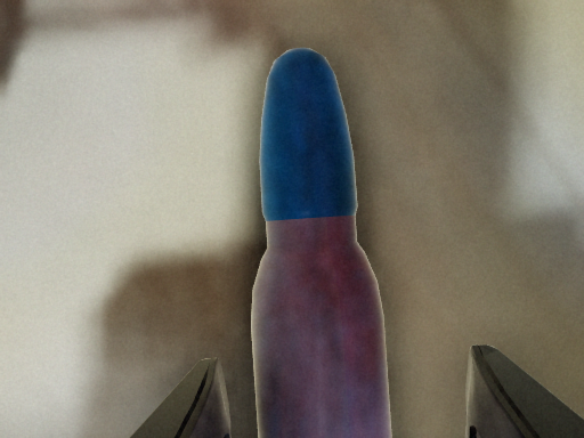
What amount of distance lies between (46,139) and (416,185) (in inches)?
2.80

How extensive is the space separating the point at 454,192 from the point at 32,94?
83mm

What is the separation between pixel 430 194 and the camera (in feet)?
0.390

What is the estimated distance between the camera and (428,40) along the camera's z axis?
0.392 feet

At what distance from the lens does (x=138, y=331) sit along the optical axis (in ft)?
0.367

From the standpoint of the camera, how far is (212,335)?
0.372 ft

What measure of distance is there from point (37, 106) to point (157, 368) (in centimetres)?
5.4

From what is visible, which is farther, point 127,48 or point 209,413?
point 127,48

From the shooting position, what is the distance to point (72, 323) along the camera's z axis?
110 millimetres

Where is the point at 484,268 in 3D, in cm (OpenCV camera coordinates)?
(3.9, 1.0, 12.0)

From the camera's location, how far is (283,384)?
0.094 meters

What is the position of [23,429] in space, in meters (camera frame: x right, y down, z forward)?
(-0.049, 0.038, 0.109)

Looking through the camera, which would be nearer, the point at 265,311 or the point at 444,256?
the point at 265,311

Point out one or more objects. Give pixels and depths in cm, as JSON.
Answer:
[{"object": "glue bottle", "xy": [305, 308], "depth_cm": 9.3}]

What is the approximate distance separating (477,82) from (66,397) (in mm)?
100

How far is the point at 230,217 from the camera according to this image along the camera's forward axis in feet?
0.374

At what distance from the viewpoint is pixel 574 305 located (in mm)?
122
